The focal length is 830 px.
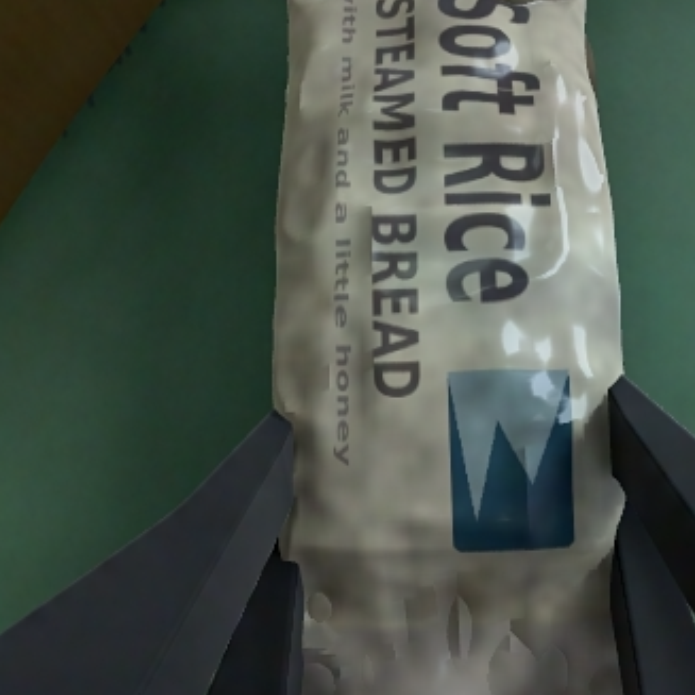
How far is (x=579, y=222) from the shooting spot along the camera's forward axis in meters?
0.101

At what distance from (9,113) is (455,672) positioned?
123 mm

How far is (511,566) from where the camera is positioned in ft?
0.330

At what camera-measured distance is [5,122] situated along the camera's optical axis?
0.146 m

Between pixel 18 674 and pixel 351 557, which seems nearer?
pixel 18 674

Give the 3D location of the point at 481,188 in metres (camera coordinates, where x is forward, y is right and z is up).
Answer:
(0.101, 0.017, 0.020)

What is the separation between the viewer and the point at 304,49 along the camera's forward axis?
113 mm

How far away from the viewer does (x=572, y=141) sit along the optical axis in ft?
0.341

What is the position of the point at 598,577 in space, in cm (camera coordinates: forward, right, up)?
(10.1, 3.1, -3.0)

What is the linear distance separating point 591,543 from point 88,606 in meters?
0.060

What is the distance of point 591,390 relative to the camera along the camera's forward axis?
0.099 meters

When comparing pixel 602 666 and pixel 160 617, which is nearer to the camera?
pixel 160 617

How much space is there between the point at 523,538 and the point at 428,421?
0.019m

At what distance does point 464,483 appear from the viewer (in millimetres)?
99

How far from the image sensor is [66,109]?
6.30 inches

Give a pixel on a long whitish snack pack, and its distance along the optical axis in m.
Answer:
[466,298], 0.098 m
